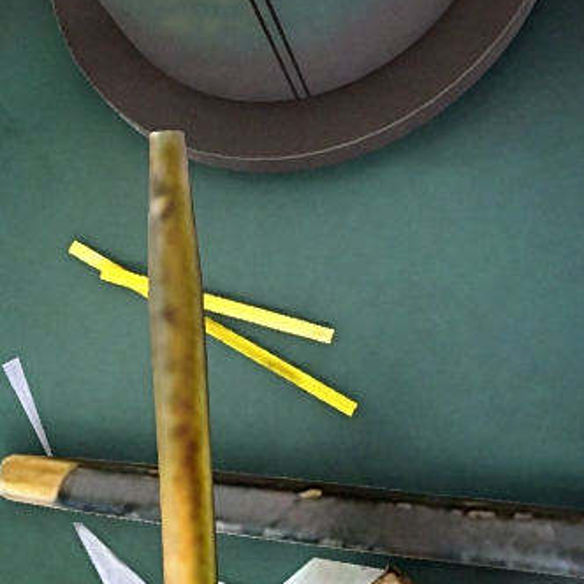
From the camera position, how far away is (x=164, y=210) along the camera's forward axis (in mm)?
213

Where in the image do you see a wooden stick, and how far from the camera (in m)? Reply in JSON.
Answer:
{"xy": [176, 289], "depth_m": 0.208}

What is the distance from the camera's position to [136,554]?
359 millimetres

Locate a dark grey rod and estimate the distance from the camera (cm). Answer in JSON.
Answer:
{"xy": [579, 539], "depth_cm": 31.2}

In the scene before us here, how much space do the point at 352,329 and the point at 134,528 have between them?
122 mm

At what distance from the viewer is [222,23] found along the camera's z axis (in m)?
0.301

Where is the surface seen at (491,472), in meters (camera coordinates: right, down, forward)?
(0.074, 0.068, 0.340)

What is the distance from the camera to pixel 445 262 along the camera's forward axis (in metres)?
0.359

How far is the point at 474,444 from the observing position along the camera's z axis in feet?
1.125

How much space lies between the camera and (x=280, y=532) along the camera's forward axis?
0.333 m

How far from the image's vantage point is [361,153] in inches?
14.34

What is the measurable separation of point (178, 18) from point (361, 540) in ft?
0.630

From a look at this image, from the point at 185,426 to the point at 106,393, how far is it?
183 millimetres

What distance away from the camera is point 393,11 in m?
0.324

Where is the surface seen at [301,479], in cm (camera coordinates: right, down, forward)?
(0.4, 7.3, 34.3)
